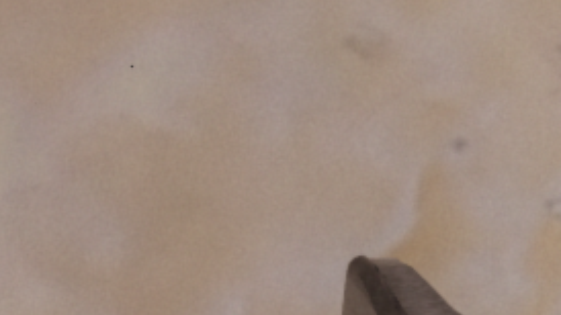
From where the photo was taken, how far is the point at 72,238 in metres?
0.264

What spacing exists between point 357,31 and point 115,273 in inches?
2.44

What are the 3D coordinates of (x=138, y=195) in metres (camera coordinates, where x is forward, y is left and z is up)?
(0.264, 0.026, -0.007)

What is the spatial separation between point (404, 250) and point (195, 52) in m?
0.053

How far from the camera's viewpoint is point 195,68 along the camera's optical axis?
26.2cm

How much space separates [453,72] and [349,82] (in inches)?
0.75

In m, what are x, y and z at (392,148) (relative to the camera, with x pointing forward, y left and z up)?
(0.268, -0.020, 0.002)

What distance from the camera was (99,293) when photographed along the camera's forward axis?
26.6 centimetres

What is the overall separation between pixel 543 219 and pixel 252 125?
2.22 inches

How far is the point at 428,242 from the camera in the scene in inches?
10.66

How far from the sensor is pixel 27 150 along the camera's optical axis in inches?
10.27

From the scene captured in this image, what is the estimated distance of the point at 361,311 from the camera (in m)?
0.137

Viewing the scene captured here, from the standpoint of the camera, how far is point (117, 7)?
0.259 m

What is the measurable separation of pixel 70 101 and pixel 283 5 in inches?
1.65

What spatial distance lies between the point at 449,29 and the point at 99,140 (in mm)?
66

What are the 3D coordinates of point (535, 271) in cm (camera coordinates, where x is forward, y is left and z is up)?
(27.4, -4.7, -2.1)

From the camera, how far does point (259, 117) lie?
26.4 cm

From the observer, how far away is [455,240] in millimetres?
271
